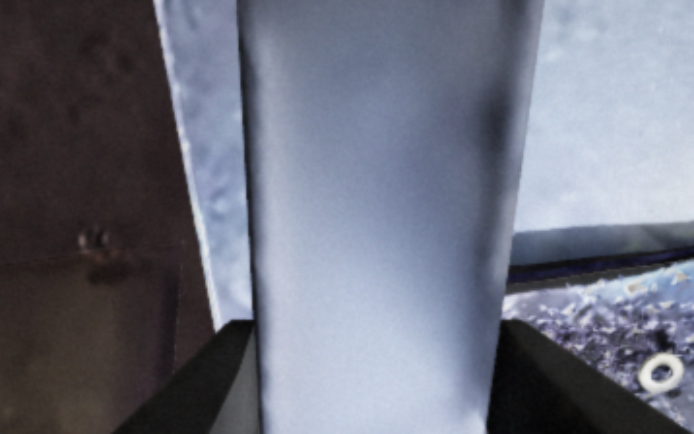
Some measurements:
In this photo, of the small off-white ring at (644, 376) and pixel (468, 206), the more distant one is the small off-white ring at (644, 376).
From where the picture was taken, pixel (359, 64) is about 3 inches away.
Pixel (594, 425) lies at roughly 2 inches from the camera.
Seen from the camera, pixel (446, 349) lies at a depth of 3 inches.
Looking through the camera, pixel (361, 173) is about 3 inches away.
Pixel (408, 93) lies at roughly 3 inches from the camera.
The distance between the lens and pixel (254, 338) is 3 inches.
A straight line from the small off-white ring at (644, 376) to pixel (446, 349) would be 10 inches long.
